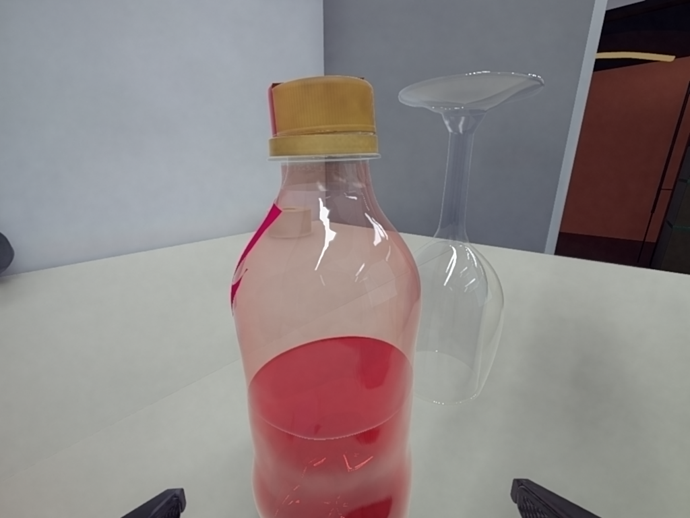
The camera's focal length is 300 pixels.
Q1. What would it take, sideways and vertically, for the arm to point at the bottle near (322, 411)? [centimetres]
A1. 0.8 to the left / 1.8 up

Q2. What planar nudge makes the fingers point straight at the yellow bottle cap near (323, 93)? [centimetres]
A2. 0.7 to the left / 9.6 up

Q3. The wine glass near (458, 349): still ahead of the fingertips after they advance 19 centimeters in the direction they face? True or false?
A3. false

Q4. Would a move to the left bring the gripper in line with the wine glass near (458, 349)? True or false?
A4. false

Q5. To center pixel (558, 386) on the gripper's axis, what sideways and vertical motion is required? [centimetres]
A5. 13.8 to the right / 4.8 down

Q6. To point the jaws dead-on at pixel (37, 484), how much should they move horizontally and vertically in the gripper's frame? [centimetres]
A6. 14.2 to the left / 5.5 down

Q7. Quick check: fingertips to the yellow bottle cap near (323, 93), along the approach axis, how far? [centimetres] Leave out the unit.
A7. 1.3

